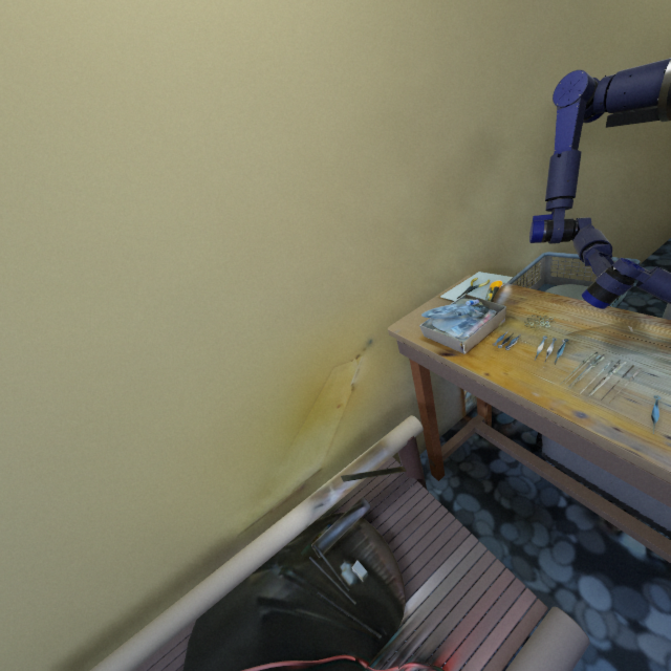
From the viewpoint of this photo, the light blue mesh basket at x=545, y=272 is 151.9 cm away.
From the viewpoint of this photo, the clear plastic sheet at x=629, y=327 is 76.3 cm away.
From the viewpoint of this photo, the point at x=295, y=648 is 79.1 cm away.
From the viewpoint of this photo, the white card at x=484, y=278 is 114.7 cm away.
